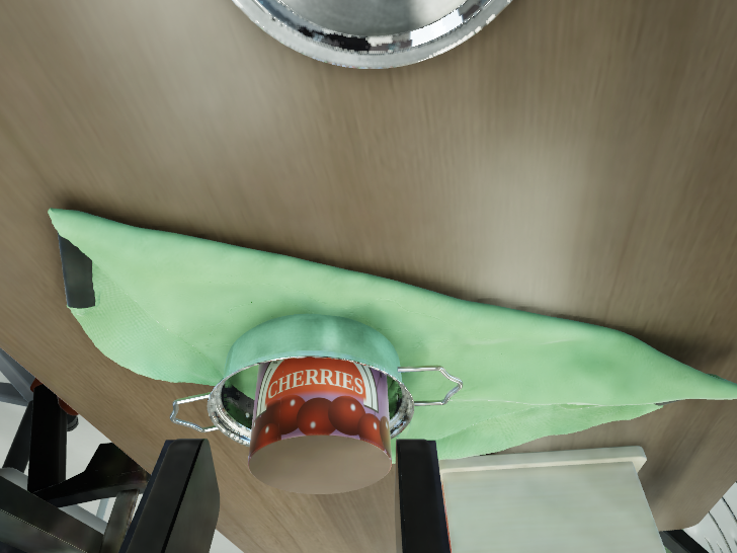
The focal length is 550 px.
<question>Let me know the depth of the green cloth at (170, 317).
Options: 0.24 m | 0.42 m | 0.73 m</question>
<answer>0.24 m</answer>
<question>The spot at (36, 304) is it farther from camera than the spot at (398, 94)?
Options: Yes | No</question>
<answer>Yes</answer>
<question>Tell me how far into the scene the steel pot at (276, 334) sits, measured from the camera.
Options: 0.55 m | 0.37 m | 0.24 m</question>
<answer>0.24 m</answer>
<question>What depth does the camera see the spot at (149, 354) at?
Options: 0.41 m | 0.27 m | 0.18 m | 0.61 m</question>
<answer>0.27 m</answer>
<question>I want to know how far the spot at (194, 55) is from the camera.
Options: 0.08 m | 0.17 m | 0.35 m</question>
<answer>0.17 m</answer>
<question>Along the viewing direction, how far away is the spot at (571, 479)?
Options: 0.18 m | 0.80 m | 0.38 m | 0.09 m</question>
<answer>0.38 m</answer>
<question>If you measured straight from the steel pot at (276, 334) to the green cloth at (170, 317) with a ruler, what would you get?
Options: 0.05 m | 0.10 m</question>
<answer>0.05 m</answer>
